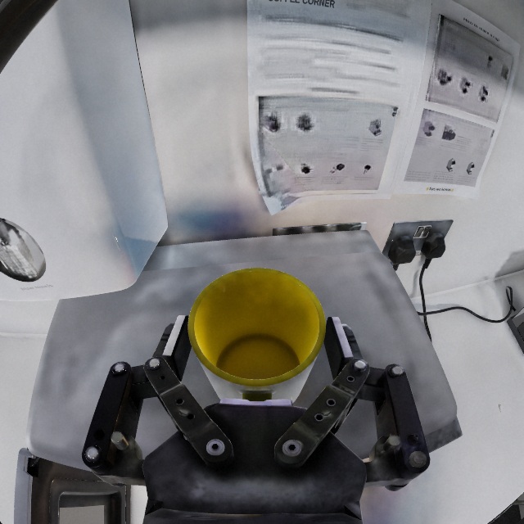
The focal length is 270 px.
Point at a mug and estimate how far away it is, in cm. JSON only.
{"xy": [255, 340], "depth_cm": 23.7}
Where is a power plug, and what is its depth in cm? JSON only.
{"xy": [400, 246], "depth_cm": 40.5}
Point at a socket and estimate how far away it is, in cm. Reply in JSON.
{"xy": [404, 226], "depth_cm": 39.2}
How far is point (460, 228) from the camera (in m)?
0.420
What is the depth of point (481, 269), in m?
0.555
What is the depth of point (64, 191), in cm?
14.3
